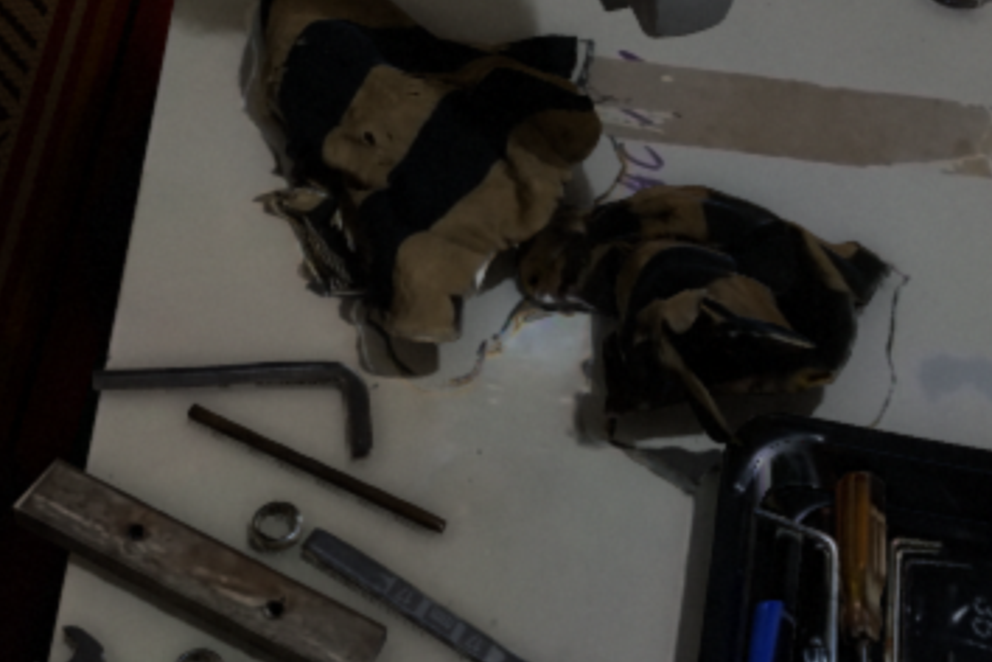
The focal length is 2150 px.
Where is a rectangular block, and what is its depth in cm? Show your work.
Position in the image: (259, 590)
Endpoints: (181, 608), (217, 538)
Span in the image = √((217 − 181)² + (608 − 538)²) = 79 px
True span ≈ 3.2 cm
Distance = focal length × true span ÷ span in the image = 2150 × 3.2 ÷ 79 = 87.1 cm
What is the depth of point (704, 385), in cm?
98.9
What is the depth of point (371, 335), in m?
1.015
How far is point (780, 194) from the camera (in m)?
1.108
